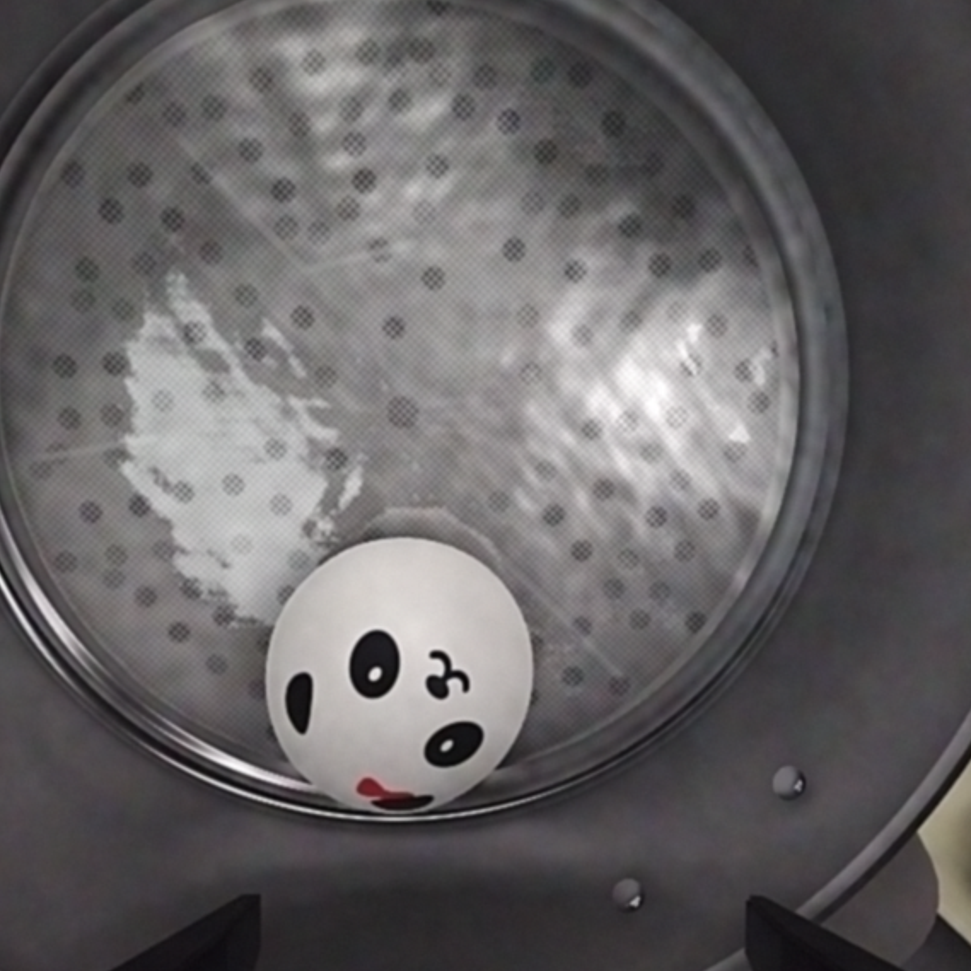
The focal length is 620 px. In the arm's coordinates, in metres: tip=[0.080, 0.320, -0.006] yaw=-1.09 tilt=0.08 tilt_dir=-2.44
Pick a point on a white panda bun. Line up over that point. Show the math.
White panda bun: pixel (407, 720)
Where the gripper would land: (492, 739)
Error right in the picture ≈ -0.019 m
Error up in the picture ≈ 0.010 m
Picture right, in the arm's axes = (cos(yaw), sin(yaw)) = (cos(-1.09), sin(-1.09)) = (0.462, -0.887)
Picture up, in the arm's axes = (-sin(yaw), cos(yaw)) = (0.887, 0.462)
Move = error right × picture right + error up × picture up = -0.019 × (0.462, -0.887) + 0.010 × (0.887, 0.462) = (0.000, 0.021) m
Target = tip + move = (0.080, 0.320) + (0.000, 0.021) = (0.080, 0.341) m
Length of the move = √(0.000² + 0.021²) = 0.021 m
Lined up already (within 0.02 m)? 0.021 ≥ 0.02, so no
